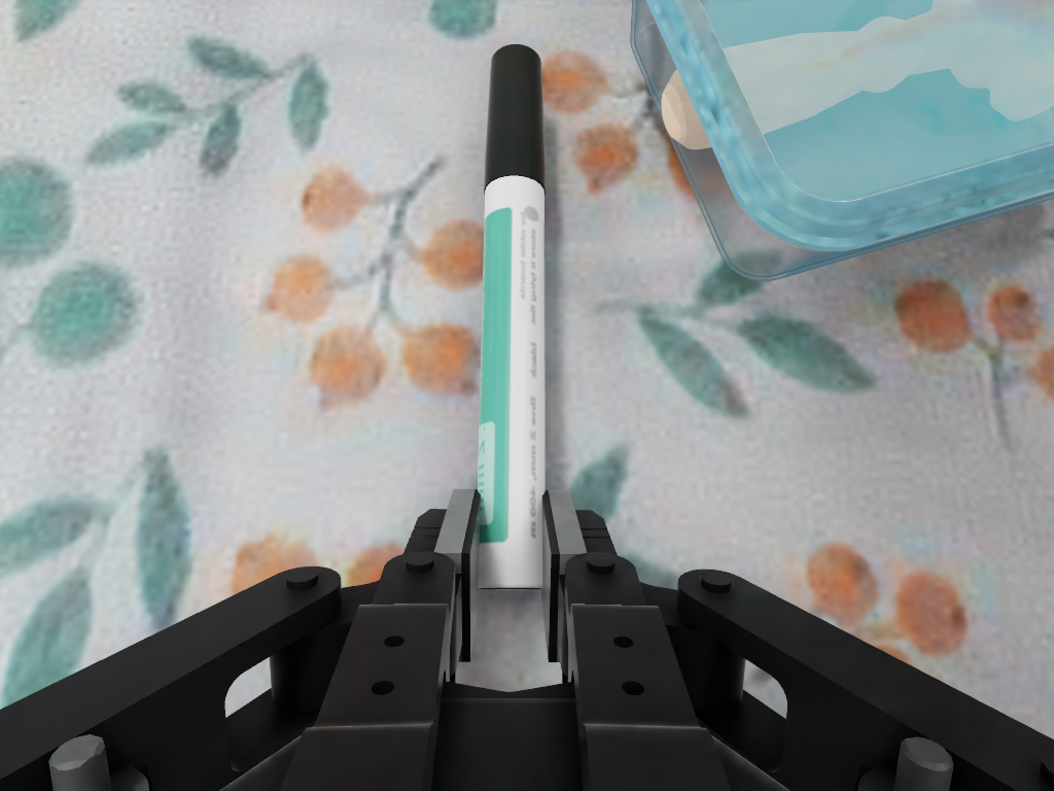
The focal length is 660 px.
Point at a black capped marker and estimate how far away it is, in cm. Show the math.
Position in the image: (524, 396)
Edge pixels: (511, 176), (511, 590)
Size in the image = 590 − 176 = 414 px
Real size ≈ 10.0 cm
Depth = focal length × real size ÷ size in the image = 660 × 10.0 ÷ 414 = 15.9 cm
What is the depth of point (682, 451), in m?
0.180
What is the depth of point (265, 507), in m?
0.173
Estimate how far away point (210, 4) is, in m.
0.213
